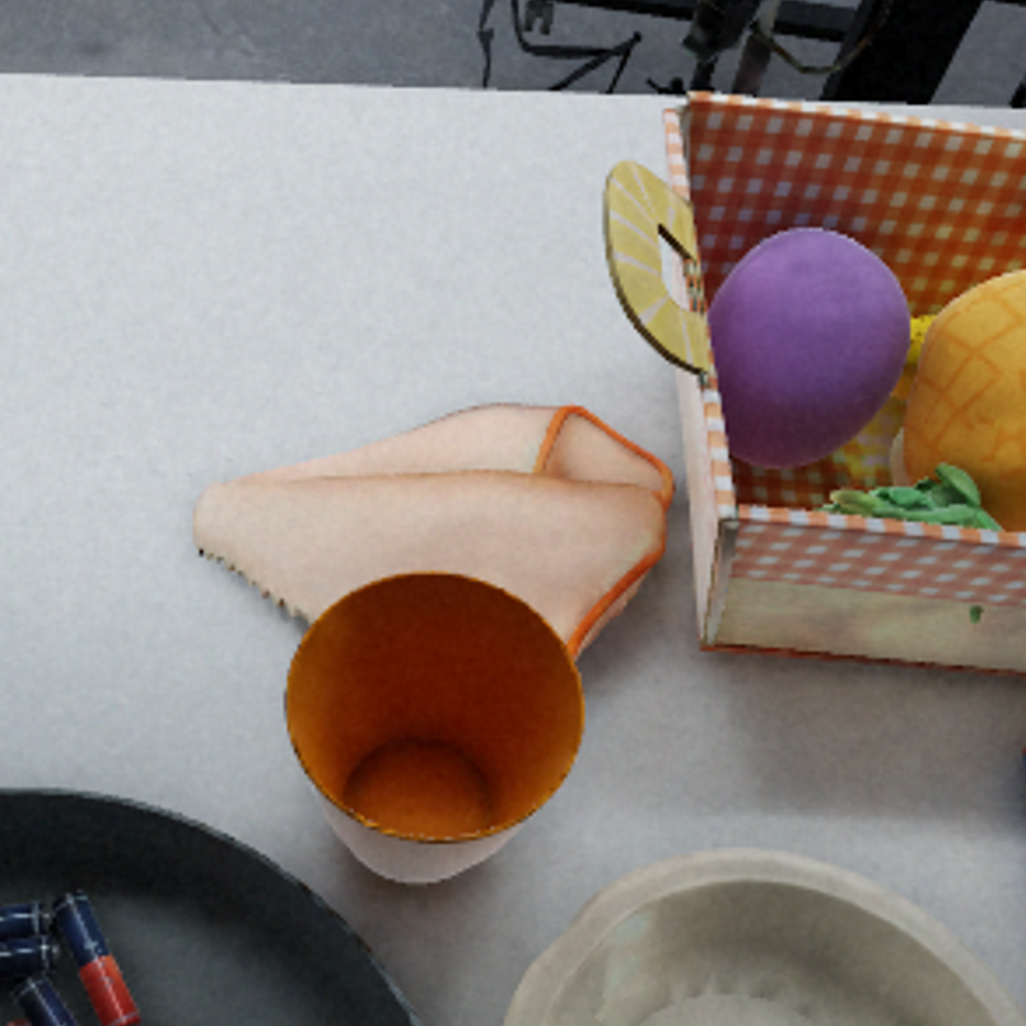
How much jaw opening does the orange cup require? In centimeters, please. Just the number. 8.1
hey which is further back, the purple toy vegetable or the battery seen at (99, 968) purple toy vegetable
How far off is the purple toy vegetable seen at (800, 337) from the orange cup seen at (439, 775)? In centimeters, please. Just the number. 19.0
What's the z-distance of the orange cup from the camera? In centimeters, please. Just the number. 37.6
